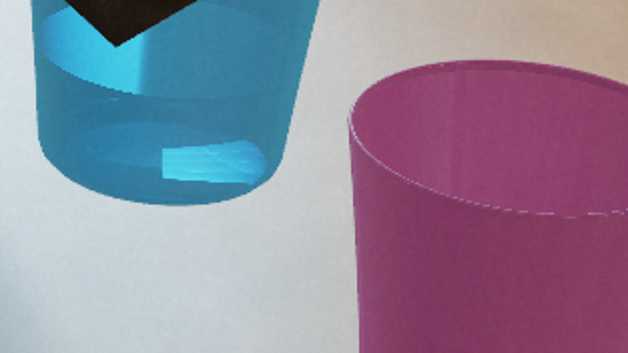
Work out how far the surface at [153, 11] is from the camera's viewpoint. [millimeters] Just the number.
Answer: 845
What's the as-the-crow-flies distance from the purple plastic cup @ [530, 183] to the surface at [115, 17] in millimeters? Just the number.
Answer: 107
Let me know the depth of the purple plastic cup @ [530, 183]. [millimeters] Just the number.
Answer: 884
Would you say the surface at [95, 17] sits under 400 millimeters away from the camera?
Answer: Nope
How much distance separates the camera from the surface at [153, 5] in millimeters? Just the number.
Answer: 844
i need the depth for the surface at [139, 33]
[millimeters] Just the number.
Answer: 849
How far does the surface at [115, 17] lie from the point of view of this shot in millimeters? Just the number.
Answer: 846
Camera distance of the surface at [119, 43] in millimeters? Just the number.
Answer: 851
